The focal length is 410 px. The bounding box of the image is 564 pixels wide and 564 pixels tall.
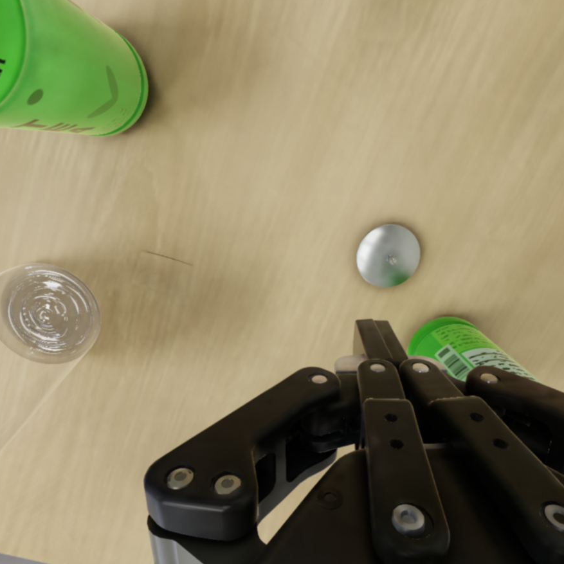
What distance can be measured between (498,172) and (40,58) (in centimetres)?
29.6

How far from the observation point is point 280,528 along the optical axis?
0.076m

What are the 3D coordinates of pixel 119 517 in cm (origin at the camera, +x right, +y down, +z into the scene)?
(-15.6, 22.6, 40.3)

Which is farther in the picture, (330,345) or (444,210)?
(330,345)

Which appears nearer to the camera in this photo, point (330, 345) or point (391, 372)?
point (391, 372)

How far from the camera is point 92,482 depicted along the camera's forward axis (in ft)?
1.278

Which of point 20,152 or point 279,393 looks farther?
point 20,152

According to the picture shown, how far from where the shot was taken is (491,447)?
0.082m

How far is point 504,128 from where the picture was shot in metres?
0.300

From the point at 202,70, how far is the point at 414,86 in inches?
5.85

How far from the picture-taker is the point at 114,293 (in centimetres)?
33.4

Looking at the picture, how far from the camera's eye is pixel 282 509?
0.404 meters

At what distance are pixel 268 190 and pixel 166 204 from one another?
77 mm

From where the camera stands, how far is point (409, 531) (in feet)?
0.211

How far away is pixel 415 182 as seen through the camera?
12.24 inches

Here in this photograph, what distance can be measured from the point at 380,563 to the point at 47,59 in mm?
195

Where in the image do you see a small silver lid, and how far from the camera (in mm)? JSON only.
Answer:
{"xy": [388, 265], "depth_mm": 316}

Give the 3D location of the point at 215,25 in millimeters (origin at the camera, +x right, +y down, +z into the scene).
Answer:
(-44, -171, 279)
